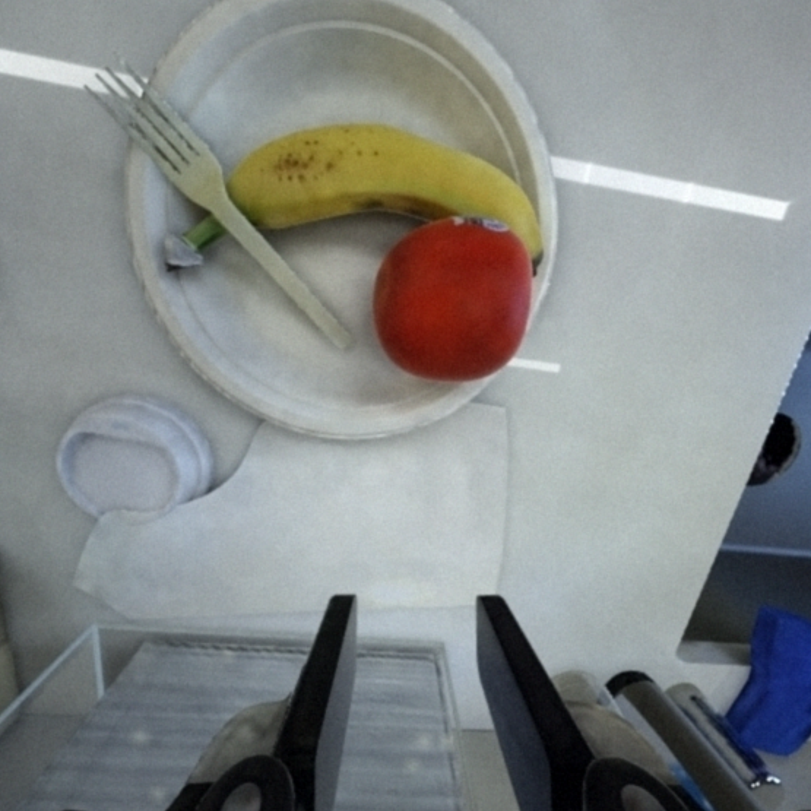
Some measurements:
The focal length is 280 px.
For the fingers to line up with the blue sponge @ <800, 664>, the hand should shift 348 mm to the right.
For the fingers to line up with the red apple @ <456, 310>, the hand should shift 18 mm to the right.
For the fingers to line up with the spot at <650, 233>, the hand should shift 156 mm to the right.
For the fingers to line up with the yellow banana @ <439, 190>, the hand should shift 15 mm to the right.
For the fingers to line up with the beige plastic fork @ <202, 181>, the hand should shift 103 mm to the left.
